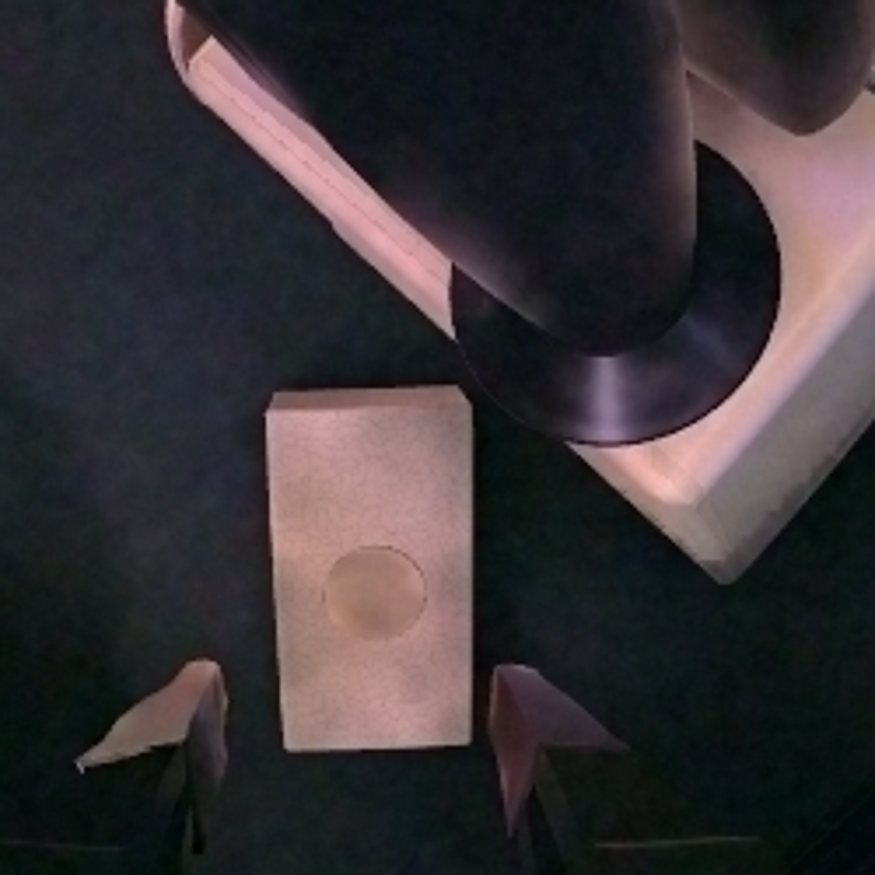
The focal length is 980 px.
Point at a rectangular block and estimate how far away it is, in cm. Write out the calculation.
Pixel: (407, 505)
Edge pixels: (273, 571), (472, 565)
Span in the image = sqrt((472 - 273)**2 + (571 - 565)**2) = 199 px
True span ~ 3.8 cm
Distance from the camera = focal length * true span / span in the image = 980 * 3.8 / 199 = 18.7 cm
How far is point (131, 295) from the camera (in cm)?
19.9
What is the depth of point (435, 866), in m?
0.211
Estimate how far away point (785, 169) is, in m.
0.066
